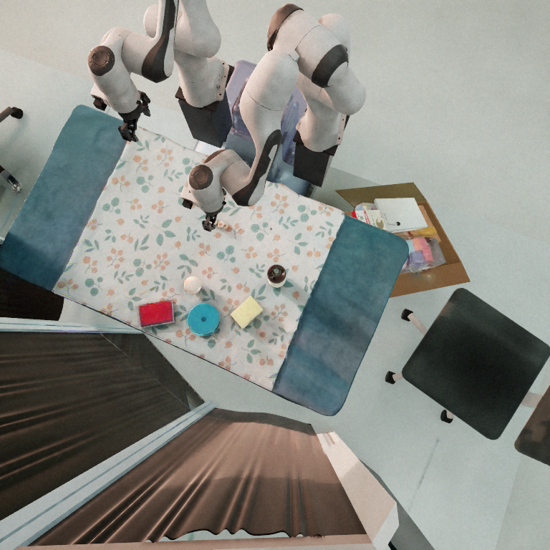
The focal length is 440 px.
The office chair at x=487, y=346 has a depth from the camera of 6.0 feet.
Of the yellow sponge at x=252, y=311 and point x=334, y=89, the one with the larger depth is the yellow sponge at x=252, y=311.
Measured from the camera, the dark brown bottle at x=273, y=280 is 4.8 feet away.
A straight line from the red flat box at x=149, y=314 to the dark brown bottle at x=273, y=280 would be 1.6 feet long.
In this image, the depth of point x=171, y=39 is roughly 3.7 feet.
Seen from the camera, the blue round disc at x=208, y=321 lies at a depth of 5.2 feet.
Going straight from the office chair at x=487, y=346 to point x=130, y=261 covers 4.8 feet.
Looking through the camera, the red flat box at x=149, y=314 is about 5.2 feet away.
